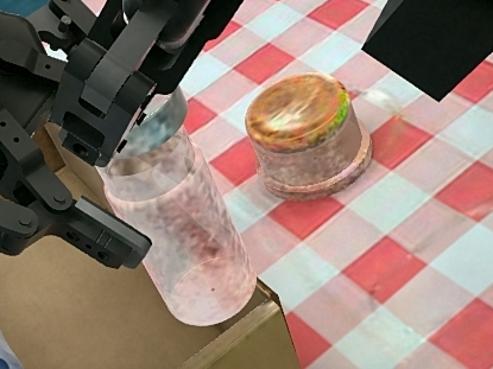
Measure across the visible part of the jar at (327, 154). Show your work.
True span ≈ 8.3 cm
Edge pixels: (261, 183), (370, 137)
Span in pixels = √((370 - 261)² + (183 - 137)²) = 118 px
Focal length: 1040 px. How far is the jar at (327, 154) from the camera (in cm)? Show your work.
Depth = focal length · true span / span in pixels = 1040 · 8.3 / 118 = 73.2 cm
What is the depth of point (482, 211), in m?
0.66
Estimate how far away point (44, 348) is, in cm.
69.4
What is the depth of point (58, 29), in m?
0.49
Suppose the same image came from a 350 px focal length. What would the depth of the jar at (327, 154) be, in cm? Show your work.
Depth = focal length · true span / span in pixels = 350 · 8.3 / 118 = 24.6 cm
